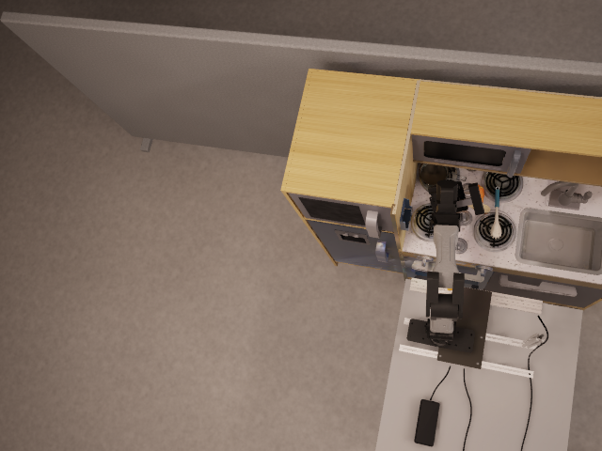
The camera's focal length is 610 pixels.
- i need the depth for point (236,94)
(1) 7.4 feet (2) 3.4 feet
- 1
- Estimate the camera's range to the appliance door located at (337,209).
(1) 9.3 feet (2) 15.1 feet (3) 5.8 feet (4) 3.6 feet
- 3
- camera to the tap spout located at (543,194) distance pls
(1) 3.4 feet (2) 6.1 feet (3) 1.0 feet (4) 1.9 feet
- 2
- For this image, determine the depth of the black box located at (427,411).
(1) 12.7 feet (2) 6.1 feet (3) 2.9 feet (4) 1.4 feet
- 2
- Seen from the camera, which is farther off, the cooking utensil located at (495,232) or point (257,222)?
(1) point (257,222) (2) the cooking utensil located at (495,232)
- 1
